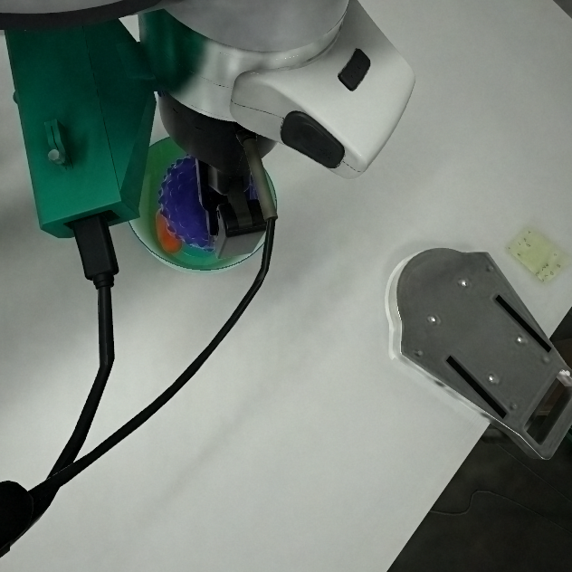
Between the spot at <361, 421> and the pale yellow sticky note at <528, 242>, the greater distance from the camera belongs to the pale yellow sticky note at <528, 242>.
The grey metal plate at <464, 317> lies at roughly 55 centimetres from the camera.
Relative to the camera, the spot at <529, 73> sits at a depth of 73 centimetres.
